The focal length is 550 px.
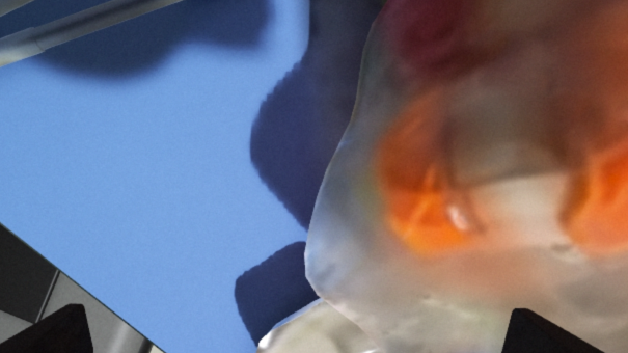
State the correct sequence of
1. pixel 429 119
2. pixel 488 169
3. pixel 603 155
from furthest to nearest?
1. pixel 429 119
2. pixel 488 169
3. pixel 603 155

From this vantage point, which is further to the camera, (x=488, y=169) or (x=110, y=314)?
(x=110, y=314)

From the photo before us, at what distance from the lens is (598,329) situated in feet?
0.568

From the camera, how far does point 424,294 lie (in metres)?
0.184

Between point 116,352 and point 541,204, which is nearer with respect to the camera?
point 541,204

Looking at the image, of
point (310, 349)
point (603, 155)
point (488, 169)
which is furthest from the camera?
point (310, 349)

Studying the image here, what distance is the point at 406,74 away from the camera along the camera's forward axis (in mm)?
188

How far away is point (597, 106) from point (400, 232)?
6.6cm

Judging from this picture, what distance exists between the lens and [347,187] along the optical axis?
0.599 feet

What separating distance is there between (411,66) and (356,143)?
31mm

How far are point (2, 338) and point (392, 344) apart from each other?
751 millimetres

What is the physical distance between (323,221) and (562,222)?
0.071 m

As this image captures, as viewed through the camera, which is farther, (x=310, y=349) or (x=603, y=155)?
(x=310, y=349)

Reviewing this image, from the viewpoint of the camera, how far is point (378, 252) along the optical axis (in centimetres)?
17.7

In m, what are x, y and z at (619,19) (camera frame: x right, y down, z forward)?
(0.075, -0.039, 0.140)

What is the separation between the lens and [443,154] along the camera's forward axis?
0.163 m

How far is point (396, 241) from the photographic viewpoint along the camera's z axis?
174 mm

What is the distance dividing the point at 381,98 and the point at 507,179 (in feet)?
0.193

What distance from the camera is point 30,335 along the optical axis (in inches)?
3.55

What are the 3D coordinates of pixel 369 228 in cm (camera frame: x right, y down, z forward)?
(1.8, 1.7, 17.6)

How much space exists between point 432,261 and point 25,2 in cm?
18.8

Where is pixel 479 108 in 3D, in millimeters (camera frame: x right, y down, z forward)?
(48, -20, 163)

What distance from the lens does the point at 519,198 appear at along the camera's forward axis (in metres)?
0.149
